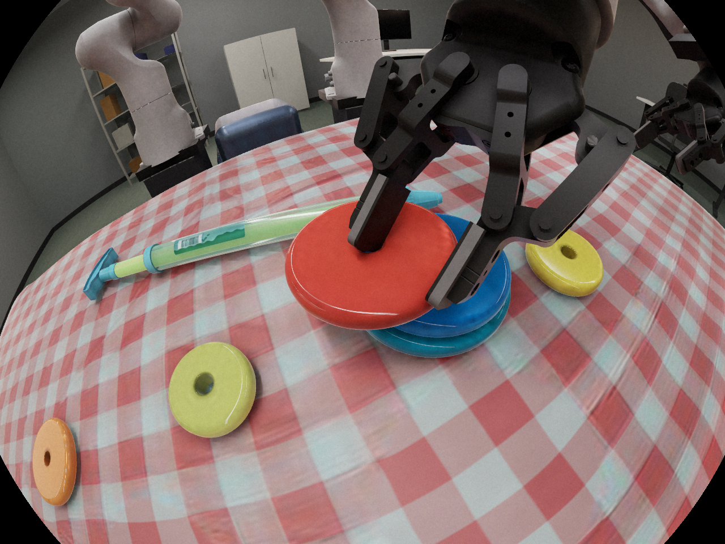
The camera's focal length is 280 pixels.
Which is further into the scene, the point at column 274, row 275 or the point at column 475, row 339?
My answer is the point at column 274, row 275.
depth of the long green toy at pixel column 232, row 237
Roughly 229 mm from the viewpoint.
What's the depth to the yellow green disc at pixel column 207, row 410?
The yellow green disc at pixel column 207, row 410 sits about 135 mm away.
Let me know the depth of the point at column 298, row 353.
It's 175 mm away.
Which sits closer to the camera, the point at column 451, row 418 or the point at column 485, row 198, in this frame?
It looks like the point at column 485, row 198 is nearer.
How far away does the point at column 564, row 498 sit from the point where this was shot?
Close to 89 mm.
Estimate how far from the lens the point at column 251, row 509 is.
I'd estimate 108 mm.
